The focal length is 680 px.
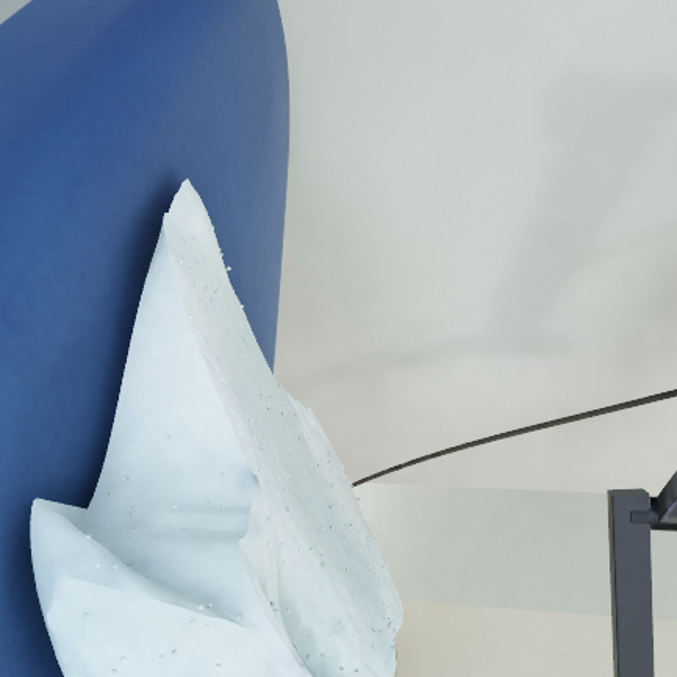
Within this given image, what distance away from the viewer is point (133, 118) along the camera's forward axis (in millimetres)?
158

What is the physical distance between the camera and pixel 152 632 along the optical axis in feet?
0.33

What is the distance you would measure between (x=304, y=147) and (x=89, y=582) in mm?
296

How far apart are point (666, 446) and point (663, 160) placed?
1.490 feet

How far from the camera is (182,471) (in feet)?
0.42

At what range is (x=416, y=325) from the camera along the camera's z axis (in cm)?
52.3

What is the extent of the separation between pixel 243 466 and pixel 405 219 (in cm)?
30.3

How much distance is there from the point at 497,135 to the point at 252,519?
279 mm

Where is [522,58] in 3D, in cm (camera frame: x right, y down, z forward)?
(7.7, -11.6, 30.8)

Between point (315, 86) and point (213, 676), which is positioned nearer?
point (213, 676)

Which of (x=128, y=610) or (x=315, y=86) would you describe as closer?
(x=128, y=610)

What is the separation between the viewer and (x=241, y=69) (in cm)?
23.7

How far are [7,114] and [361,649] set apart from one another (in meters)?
0.13

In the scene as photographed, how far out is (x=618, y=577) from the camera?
1.550ft

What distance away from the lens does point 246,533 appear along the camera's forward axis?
0.11 m

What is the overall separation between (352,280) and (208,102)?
27.6 centimetres

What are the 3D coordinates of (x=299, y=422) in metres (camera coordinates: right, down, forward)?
(-0.011, 0.023, 0.184)

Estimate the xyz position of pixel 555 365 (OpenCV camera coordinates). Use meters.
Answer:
(0.177, 0.024, 0.565)

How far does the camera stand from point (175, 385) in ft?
0.45

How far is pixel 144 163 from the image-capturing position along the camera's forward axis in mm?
158
